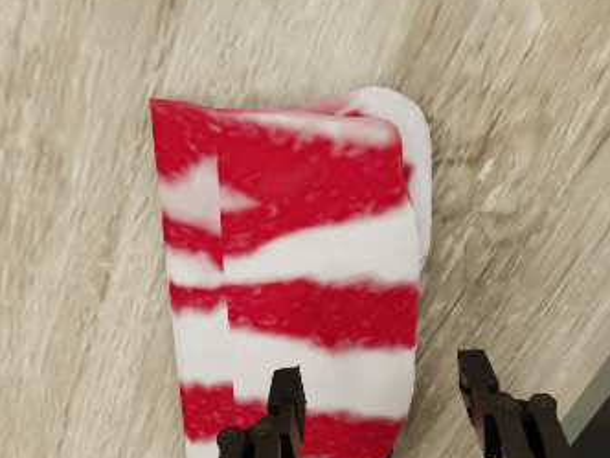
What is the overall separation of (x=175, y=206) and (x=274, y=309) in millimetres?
64

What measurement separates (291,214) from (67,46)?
0.108 m

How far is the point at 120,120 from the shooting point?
0.213m

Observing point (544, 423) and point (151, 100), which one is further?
point (151, 100)

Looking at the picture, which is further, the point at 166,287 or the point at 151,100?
the point at 166,287

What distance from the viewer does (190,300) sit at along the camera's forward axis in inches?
9.36

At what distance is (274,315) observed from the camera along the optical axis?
9.31 inches

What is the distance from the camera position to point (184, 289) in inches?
9.26

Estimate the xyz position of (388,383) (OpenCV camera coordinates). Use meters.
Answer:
(0.042, 0.076, 0.251)

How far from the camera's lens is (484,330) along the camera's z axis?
0.251 metres

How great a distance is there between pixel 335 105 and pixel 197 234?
0.266 feet

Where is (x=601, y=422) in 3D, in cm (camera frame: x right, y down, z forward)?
(86.9, 56.3, 142.2)

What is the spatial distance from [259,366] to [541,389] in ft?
0.496

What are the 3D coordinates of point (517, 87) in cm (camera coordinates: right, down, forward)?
(8.8, -5.8, 19.9)

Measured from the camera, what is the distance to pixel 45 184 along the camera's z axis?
0.227m

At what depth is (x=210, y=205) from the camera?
0.217 meters

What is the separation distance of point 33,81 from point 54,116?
15 millimetres

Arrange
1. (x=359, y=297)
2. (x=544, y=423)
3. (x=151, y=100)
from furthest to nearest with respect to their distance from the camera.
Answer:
(x=359, y=297) → (x=151, y=100) → (x=544, y=423)

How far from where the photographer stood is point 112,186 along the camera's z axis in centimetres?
22.6

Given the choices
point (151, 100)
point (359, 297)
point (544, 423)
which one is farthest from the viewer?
point (359, 297)

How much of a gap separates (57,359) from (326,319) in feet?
0.455

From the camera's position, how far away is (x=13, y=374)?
0.893 ft
